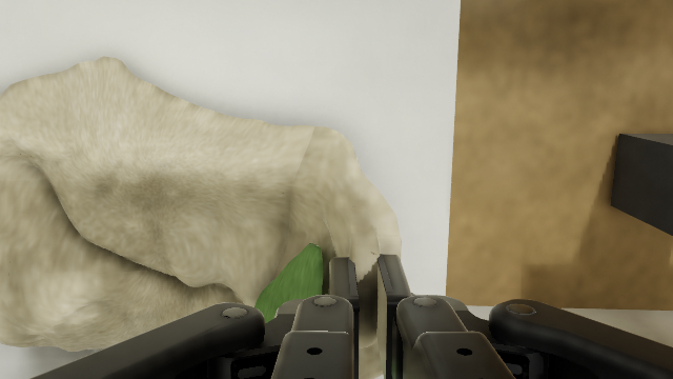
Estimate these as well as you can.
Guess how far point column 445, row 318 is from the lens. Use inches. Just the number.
4.0
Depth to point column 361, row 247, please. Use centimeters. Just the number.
14.9
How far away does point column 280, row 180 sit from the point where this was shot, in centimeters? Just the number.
19.4
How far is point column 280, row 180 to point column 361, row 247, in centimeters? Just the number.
5.7
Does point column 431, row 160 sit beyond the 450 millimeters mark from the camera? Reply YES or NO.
NO
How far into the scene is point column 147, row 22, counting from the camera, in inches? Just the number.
8.0
